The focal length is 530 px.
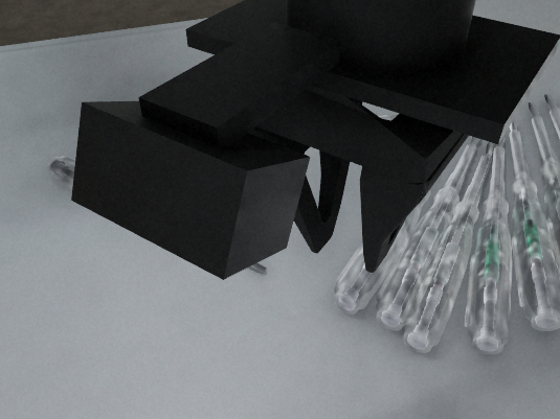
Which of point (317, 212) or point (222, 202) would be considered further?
point (317, 212)

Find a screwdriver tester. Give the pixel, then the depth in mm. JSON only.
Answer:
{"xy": [533, 296], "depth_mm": 227}

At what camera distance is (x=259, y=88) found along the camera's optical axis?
0.368 ft

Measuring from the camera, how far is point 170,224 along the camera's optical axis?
105 mm

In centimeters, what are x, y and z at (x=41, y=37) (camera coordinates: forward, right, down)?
(187.8, -82.1, -59.5)

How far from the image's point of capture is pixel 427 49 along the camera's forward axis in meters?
0.146

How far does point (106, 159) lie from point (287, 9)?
8.1cm

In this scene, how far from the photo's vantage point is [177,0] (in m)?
1.966

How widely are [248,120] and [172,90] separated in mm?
17

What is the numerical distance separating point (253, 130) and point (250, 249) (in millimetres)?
81

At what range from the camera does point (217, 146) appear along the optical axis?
4.07 inches

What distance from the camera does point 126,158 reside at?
10.8 centimetres

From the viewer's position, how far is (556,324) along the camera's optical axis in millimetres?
223

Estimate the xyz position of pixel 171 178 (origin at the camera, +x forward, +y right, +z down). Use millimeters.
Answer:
(103, -21, -6)

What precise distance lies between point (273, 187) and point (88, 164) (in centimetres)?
4.0

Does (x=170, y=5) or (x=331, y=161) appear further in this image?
(x=170, y=5)

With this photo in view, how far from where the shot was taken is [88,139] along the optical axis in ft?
0.369

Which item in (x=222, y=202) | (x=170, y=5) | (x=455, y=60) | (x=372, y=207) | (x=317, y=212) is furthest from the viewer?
(x=170, y=5)
